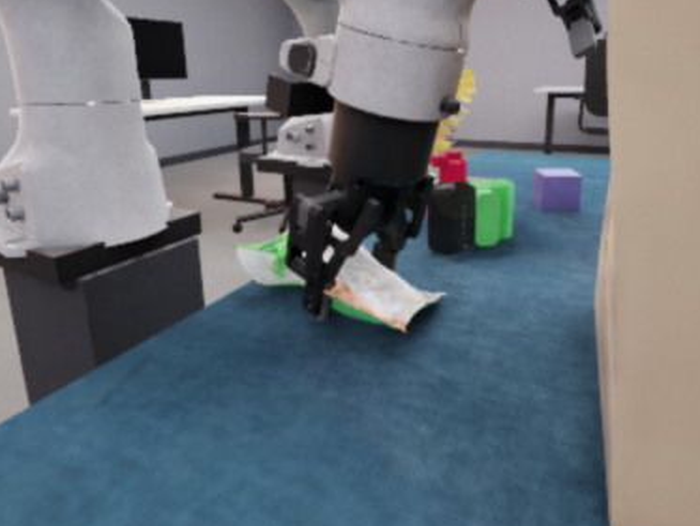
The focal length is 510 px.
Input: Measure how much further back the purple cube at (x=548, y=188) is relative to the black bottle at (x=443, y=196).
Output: 15.5 cm
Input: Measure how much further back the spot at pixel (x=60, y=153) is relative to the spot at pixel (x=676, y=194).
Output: 32.4 cm
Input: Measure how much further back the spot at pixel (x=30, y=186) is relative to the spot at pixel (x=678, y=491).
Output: 29.5 cm
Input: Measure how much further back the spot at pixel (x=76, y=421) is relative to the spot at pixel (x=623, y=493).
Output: 9.6 cm
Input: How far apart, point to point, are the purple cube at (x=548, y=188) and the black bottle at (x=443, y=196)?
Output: 23.3 cm
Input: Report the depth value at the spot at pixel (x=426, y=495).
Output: 24.5 cm
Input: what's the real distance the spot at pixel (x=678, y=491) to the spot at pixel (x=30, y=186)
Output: 54.3 cm
